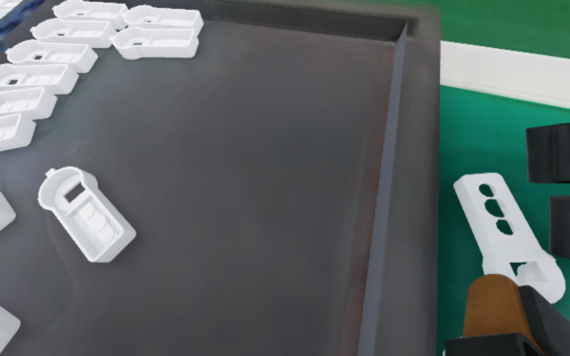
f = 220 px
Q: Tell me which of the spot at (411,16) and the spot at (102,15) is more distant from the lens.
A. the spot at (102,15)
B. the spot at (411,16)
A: A. the spot at (102,15)
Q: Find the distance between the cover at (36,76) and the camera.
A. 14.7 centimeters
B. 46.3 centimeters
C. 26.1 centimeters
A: A. 14.7 centimeters
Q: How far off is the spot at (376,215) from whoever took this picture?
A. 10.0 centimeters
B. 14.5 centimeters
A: A. 10.0 centimeters
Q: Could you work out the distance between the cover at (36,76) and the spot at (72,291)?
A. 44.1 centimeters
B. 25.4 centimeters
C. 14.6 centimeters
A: C. 14.6 centimeters
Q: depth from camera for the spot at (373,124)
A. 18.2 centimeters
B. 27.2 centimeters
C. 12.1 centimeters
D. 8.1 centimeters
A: C. 12.1 centimeters
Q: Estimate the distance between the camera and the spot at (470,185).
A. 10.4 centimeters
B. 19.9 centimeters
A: A. 10.4 centimeters
